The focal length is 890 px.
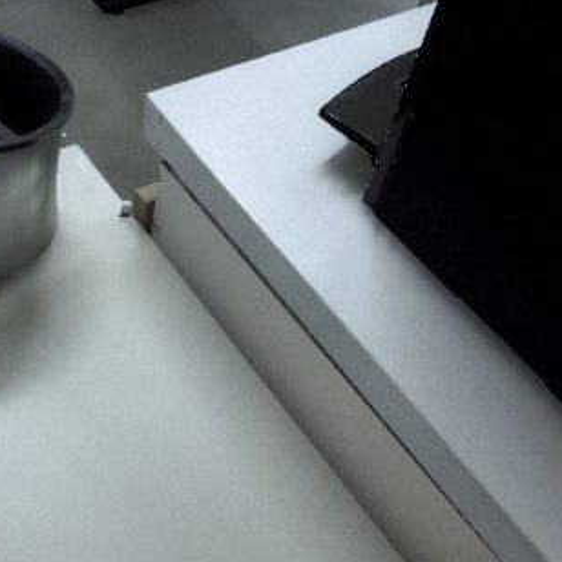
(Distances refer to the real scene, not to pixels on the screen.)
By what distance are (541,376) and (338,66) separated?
0.34 metres

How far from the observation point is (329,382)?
656 mm

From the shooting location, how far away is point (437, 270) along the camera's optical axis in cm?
64.4

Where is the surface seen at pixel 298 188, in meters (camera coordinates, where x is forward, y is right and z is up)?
(0.685, 0.013, 0.070)

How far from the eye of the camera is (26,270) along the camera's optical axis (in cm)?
74.5

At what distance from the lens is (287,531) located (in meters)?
0.65

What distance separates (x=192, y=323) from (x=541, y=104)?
0.34m

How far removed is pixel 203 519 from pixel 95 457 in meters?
0.09

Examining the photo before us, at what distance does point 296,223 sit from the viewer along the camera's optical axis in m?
0.66

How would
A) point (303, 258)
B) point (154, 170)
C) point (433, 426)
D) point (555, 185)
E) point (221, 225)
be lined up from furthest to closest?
point (154, 170), point (221, 225), point (303, 258), point (433, 426), point (555, 185)

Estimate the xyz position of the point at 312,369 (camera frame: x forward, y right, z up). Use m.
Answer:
(0.668, 0.023, -0.066)

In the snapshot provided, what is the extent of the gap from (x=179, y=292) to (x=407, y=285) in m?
0.21

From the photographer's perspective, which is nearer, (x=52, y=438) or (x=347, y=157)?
(x=52, y=438)

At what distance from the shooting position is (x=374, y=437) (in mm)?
634

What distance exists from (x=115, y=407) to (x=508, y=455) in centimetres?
29.1

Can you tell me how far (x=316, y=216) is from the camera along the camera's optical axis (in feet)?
2.20

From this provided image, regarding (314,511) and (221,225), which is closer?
(314,511)

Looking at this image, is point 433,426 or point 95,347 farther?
point 95,347

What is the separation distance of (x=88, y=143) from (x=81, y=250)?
1.18 meters

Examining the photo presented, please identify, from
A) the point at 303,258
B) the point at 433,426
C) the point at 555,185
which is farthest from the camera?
the point at 303,258

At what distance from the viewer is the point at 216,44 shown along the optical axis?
2206mm

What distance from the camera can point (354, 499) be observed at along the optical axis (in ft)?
2.21

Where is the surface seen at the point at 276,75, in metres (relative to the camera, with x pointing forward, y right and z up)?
(0.769, -0.004, 0.176)
